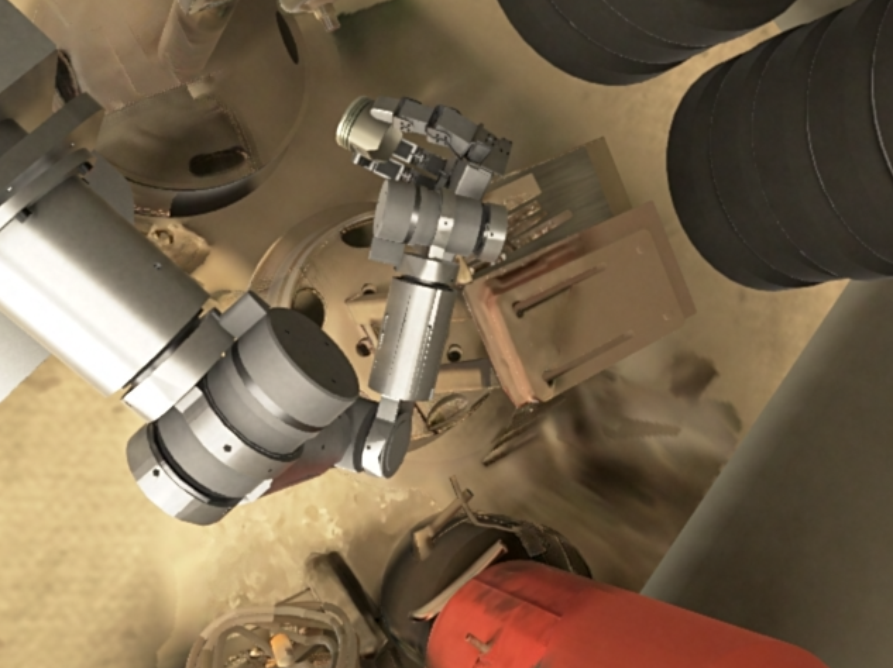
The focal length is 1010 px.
- Is the brown metal box at (629, 281) small enough across to fit a 0.3 m opening?
- Yes.
- What distance is there between the brown metal box at (629, 281) and the silver metal engine piston at (360, 131) in metres? Tell me briefly.
- About 0.60 m, straight-line.
- Which one is more in the foreground, the silver metal engine piston or the brown metal box at (629, 281)? Answer in a sentence.
- The nearer one is the silver metal engine piston.
